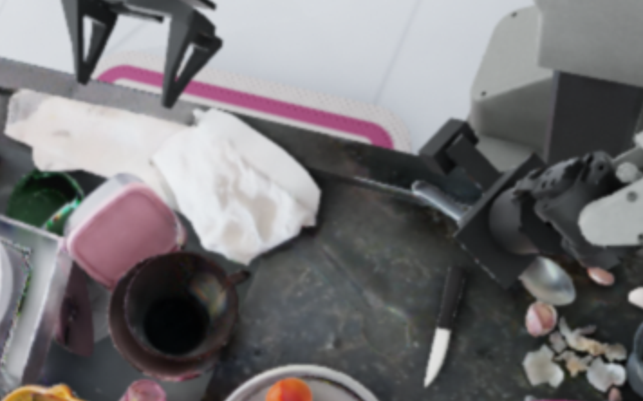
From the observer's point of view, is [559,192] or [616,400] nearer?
[559,192]

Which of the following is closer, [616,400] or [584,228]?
[584,228]

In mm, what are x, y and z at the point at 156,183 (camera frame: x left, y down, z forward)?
(215, -22, 1083)

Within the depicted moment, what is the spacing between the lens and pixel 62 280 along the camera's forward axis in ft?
3.483

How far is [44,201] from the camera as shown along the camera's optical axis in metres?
1.157

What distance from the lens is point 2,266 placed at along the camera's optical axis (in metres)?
1.066

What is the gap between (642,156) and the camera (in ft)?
2.137

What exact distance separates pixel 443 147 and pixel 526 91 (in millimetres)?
910

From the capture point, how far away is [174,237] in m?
1.078

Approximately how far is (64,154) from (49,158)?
2.2 cm

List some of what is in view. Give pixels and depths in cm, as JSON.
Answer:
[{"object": "steel spoon", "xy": [555, 280], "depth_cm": 80.9}, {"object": "small knife", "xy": [452, 302], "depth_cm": 94.2}, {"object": "white cloth", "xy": [205, 170], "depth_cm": 103.5}]

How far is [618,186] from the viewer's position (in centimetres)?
60.5

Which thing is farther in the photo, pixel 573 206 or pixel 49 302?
pixel 49 302

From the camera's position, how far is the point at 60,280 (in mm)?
1058

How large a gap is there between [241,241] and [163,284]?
0.410ft

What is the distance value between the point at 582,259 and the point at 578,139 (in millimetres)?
748

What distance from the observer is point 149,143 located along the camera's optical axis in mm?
1094

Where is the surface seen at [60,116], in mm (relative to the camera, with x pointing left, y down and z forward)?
(359, -116, 1145)
